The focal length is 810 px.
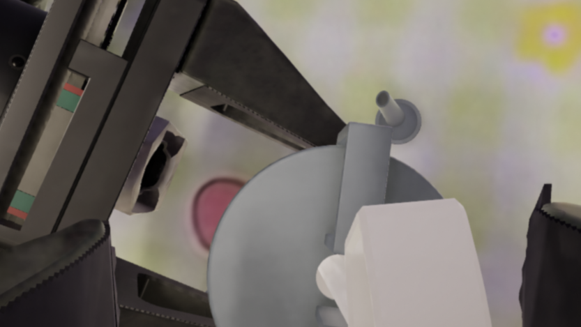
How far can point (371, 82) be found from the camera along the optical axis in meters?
0.369

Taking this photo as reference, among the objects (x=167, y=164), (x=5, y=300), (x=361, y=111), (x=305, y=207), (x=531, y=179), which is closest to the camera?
(x=5, y=300)

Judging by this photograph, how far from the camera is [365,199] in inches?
5.29

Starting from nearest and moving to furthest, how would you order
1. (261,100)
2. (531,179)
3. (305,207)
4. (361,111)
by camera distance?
(305,207), (261,100), (531,179), (361,111)

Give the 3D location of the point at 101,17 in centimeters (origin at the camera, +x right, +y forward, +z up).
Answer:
(-4.1, 17.4, 3.2)

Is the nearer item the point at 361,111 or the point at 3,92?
the point at 3,92

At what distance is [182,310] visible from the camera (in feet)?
0.721

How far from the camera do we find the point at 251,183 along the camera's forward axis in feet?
0.521

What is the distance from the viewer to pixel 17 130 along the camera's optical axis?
165 millimetres

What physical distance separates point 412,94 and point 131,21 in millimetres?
147

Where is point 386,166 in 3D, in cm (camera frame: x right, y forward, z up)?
(1.6, 13.5, -0.1)

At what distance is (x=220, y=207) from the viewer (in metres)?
0.379

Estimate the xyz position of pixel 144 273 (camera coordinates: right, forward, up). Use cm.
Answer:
(-4.0, 22.0, -3.0)

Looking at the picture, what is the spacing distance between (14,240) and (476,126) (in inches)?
9.28

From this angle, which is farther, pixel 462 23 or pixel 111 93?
pixel 462 23

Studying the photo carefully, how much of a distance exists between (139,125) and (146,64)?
0.042 ft

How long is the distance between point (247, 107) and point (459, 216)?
12.0 centimetres

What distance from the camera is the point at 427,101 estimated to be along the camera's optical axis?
1.183ft

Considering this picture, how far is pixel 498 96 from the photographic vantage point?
353 mm

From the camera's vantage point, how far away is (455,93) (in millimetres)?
358

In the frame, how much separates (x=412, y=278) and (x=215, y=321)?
0.103 meters

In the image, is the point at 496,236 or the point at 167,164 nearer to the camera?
the point at 167,164

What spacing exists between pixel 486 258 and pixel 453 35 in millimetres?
99
